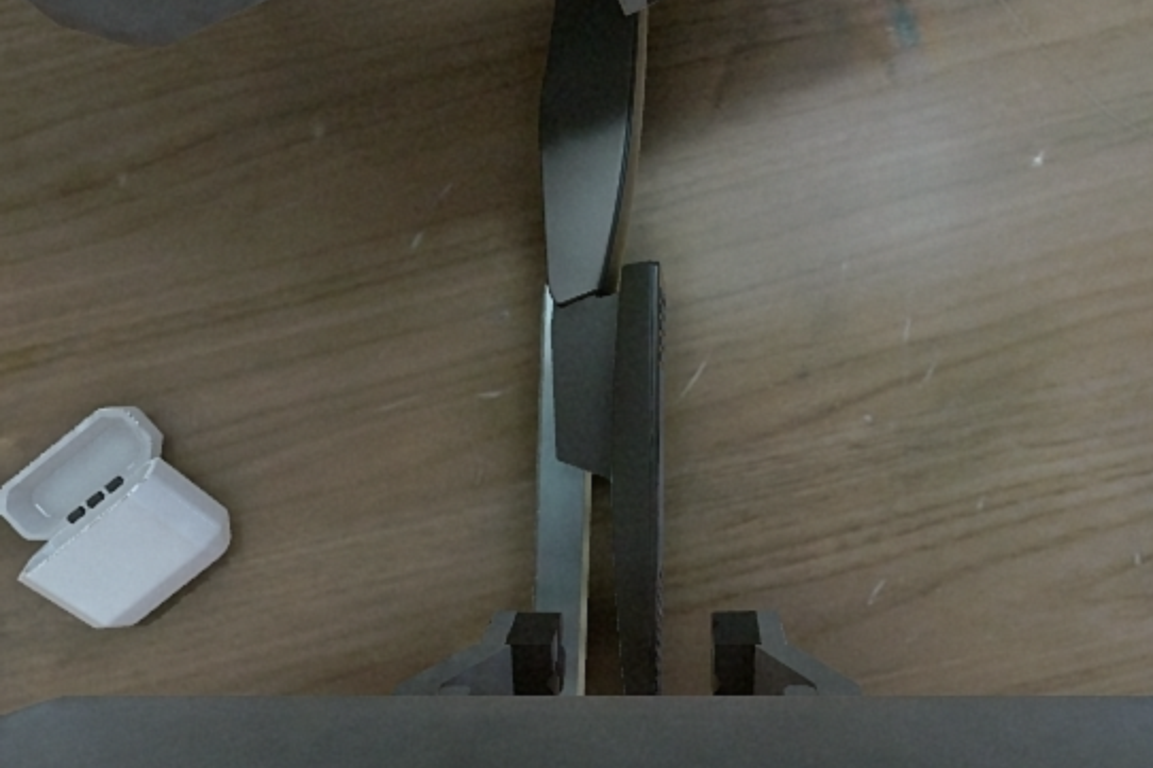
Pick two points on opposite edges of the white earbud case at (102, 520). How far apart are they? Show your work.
Physical size ≈ 5.6 cm
Endpoints: (47, 451), (165, 598)
Size in the image = √((165 - 47)² + (598 - 451)²) = 189 px
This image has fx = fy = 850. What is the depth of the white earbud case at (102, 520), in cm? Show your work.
Depth = focal length × physical size / size in the image = 850 × 5.6 / 189 = 25.2 cm
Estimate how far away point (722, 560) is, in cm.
27.0
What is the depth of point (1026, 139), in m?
0.265
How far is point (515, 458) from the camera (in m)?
0.270
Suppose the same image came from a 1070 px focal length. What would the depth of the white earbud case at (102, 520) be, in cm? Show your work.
Depth = focal length × physical size / size in the image = 1070 × 5.6 / 189 = 31.7 cm
